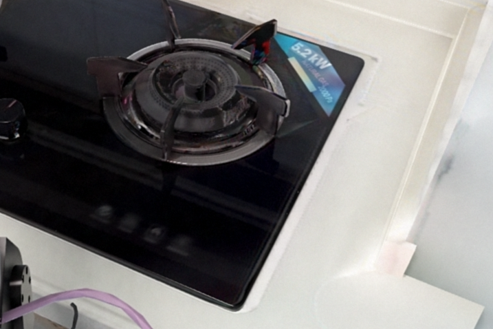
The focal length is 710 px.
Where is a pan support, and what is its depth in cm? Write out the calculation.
Position in the image: (106, 76)
Edge pixels: (98, 91), (268, 59)
Apparent span = √((268 − 98)² + (91 − 59)²) = 173 px
Physical span ≈ 21.4 cm
Distance = focal length × physical span / apparent span = 710 × 21.4 / 173 = 87.8 cm
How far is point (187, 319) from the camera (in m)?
0.67
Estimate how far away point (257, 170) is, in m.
0.78
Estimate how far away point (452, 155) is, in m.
0.58
